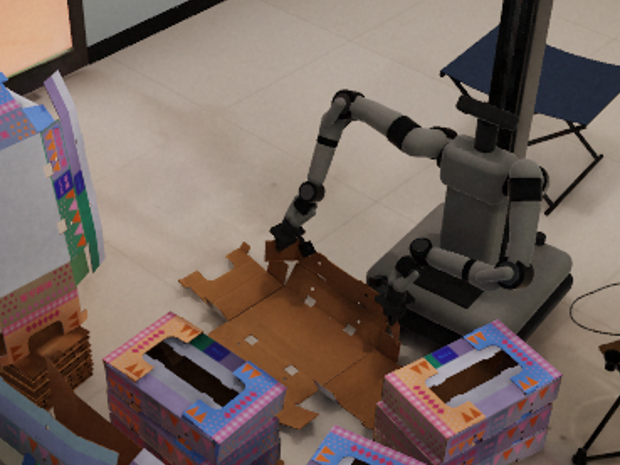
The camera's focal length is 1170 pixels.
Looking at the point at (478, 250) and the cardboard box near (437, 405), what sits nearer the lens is the cardboard box near (437, 405).
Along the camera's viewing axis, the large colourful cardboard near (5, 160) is 2.93 meters out.
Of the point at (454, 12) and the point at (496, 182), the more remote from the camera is the point at (454, 12).
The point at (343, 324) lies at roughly 3.57 meters from the camera.
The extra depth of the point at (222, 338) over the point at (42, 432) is 0.78 meters.
